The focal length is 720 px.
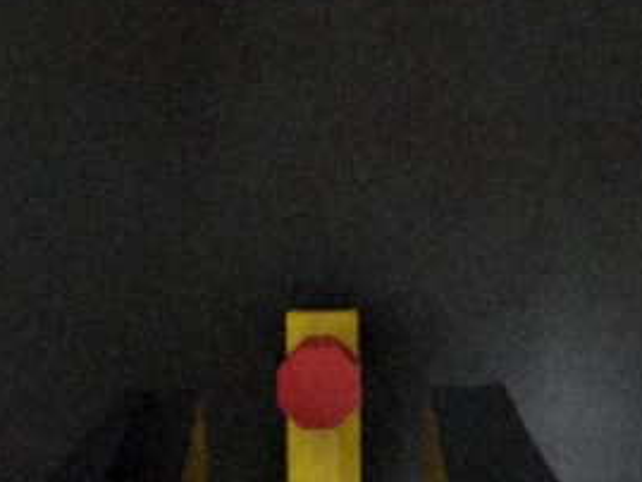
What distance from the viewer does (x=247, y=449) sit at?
0.183 m

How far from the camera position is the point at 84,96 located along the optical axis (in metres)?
0.190

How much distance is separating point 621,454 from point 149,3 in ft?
0.557

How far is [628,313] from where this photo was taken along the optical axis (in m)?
0.183

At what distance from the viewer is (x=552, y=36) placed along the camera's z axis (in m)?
0.188

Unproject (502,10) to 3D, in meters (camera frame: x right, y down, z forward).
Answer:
(0.049, -0.062, 0.189)

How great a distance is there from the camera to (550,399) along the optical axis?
18.2cm

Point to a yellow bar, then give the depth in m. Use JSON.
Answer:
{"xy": [325, 440], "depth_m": 0.166}

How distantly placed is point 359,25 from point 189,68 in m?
0.047

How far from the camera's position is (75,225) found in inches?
7.39

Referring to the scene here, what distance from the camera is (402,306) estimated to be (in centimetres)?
18.5

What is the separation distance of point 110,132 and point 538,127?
0.113 metres

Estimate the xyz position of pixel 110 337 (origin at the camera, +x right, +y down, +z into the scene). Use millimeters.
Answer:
(-54, 25, 186)

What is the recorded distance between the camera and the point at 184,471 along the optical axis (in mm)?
111
